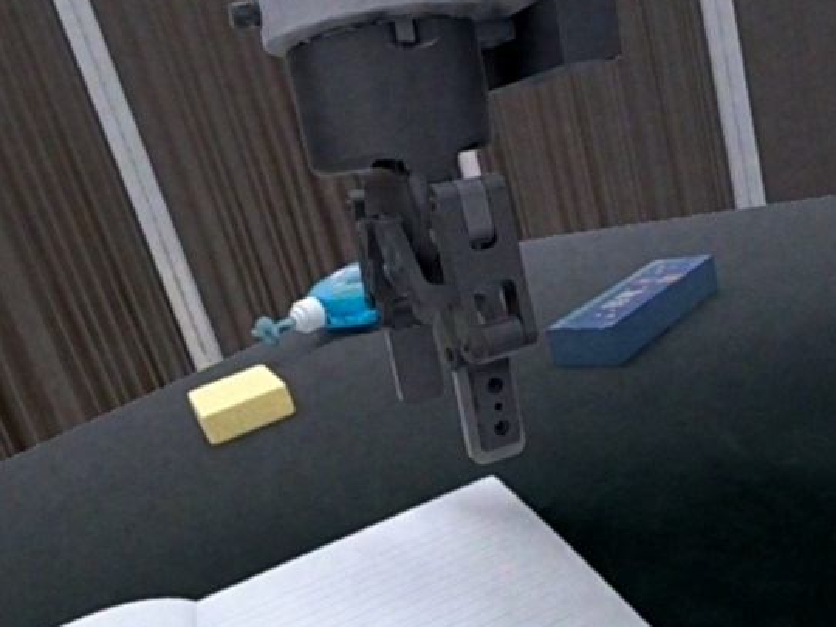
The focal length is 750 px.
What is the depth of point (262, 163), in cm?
123.5
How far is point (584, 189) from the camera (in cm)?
127.9
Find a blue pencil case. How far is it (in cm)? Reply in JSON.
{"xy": [632, 324], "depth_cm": 51.0}
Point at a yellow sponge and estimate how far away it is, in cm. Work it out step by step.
Position in the image: (229, 403)
Endpoints: (198, 420), (284, 385)
Size in the image = √((284 − 198)² + (420 − 385)²) = 93 px
True size ≈ 7.0 cm
Distance from the camera = focal length × true size ÷ size in the image = 750 × 7.0 ÷ 93 = 56.5 cm
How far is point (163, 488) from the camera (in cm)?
50.7
